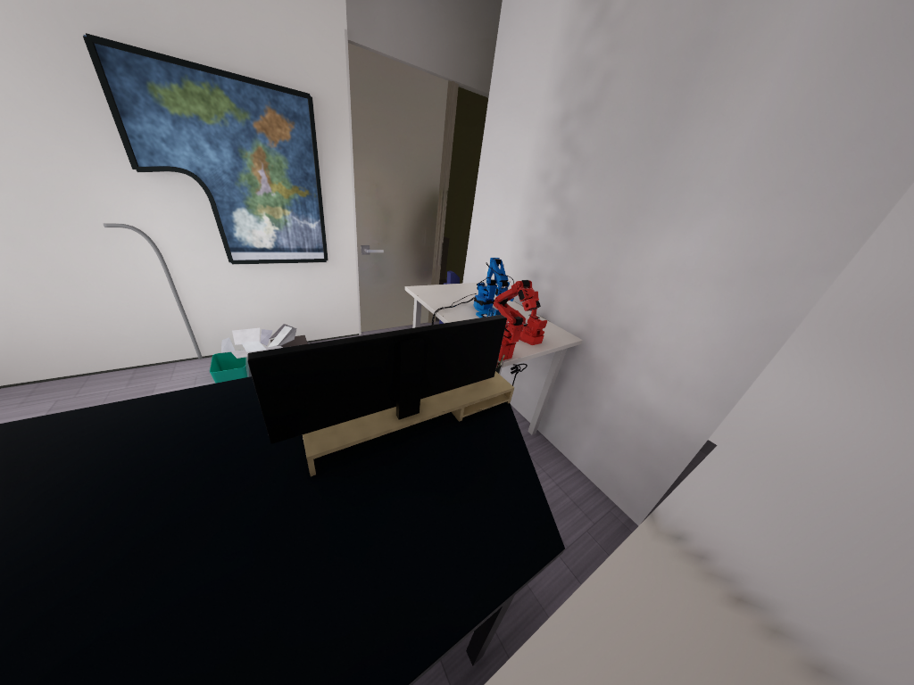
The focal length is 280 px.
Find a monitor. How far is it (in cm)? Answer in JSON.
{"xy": [353, 375], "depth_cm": 61.9}
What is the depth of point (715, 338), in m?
1.01
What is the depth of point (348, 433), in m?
0.68
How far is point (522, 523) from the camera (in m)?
0.61
